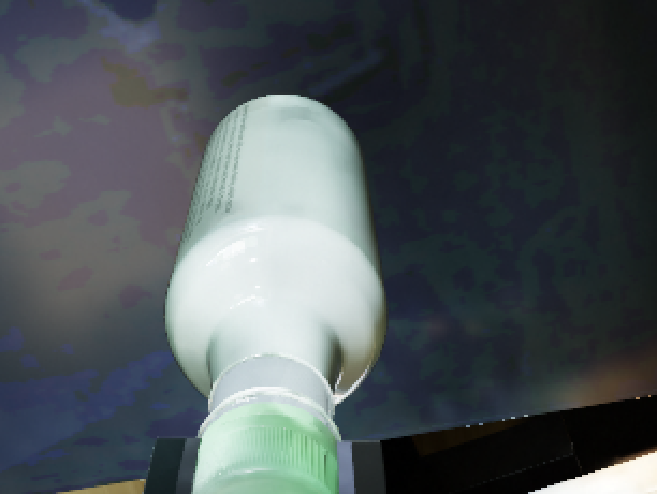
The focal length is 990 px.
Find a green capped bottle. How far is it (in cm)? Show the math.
Position in the image: (271, 185)
Edge pixels: (174, 265), (381, 268)
Apparent span = sqrt((381 - 174)**2 + (268 - 265)**2) = 207 px
True span ~ 4.3 cm
Depth = focal length * true span / apparent span = 990 * 4.3 / 207 = 20.6 cm
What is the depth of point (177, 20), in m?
0.372
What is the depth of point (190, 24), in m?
0.373
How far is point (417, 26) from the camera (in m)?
0.372
